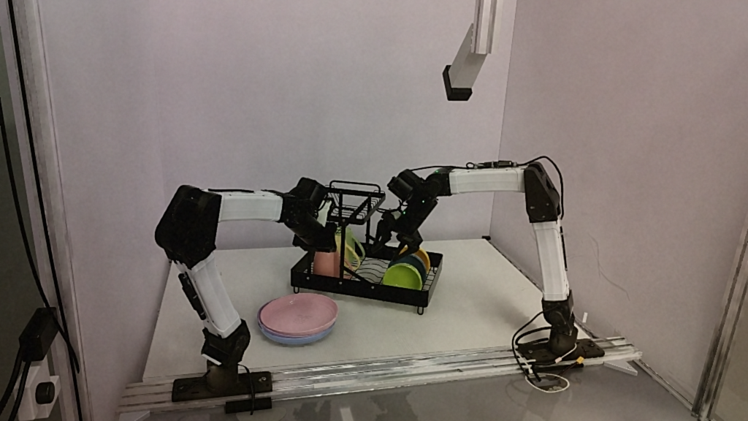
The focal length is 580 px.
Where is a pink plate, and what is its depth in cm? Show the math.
Location: (289, 310)
Endpoints: (260, 314), (338, 314)
Size in pixels = 338 - 260 = 78 px
True size ≈ 19.9 cm
Distance from the camera = focal length × true size / size in pixels = 580 × 19.9 / 78 = 148.0 cm
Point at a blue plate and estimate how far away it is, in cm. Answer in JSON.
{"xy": [292, 340], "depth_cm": 138.4}
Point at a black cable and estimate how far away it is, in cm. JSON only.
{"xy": [75, 389], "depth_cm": 81.3}
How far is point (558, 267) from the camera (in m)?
1.331
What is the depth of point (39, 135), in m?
0.719
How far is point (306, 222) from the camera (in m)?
1.285
